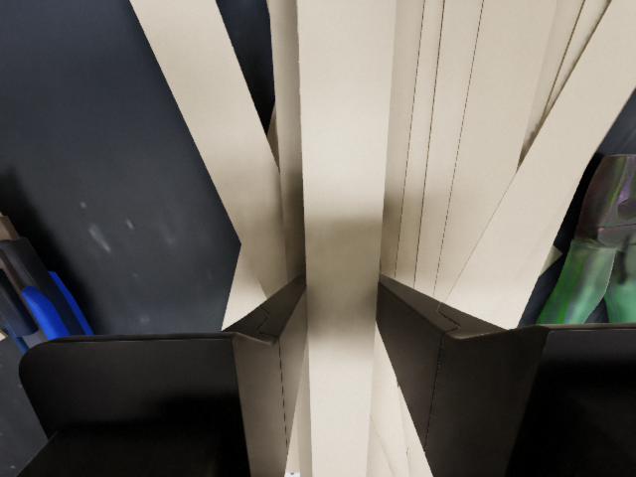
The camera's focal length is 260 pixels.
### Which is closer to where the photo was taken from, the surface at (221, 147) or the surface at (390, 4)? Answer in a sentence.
That would be the surface at (390, 4).

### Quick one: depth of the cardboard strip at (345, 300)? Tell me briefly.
Roughly 97 millimeters from the viewpoint.

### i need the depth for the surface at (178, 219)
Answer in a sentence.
I'd say 124 millimeters.

